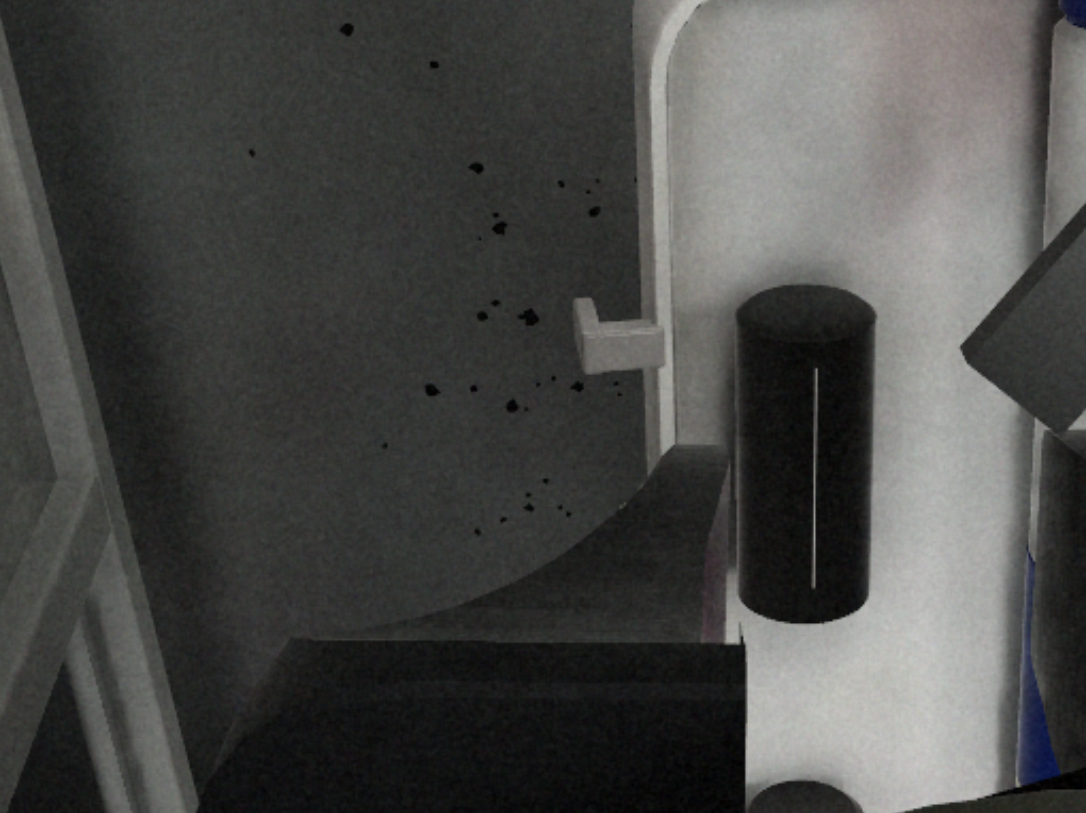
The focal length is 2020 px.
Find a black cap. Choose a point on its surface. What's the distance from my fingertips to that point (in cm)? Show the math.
Where the fingertips would meet: at (883, 559), depth ≈ 16.1 cm
Black cap: at (801, 394), depth ≈ 21.9 cm
Ahead = object depth - fingertip depth = 21.9 - 16.1 = 5.8 cm
Right of the fingertips ≈ -0.4 cm
Down from the fingertips ≈ -1.2 cm
Distance = √(ahead² + right² + down²) = √(5.8² + (-0.4)² + (-1.2)²) = 5.9 cm
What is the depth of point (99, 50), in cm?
88.5
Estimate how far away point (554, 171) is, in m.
0.926
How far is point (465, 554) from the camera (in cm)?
100.3
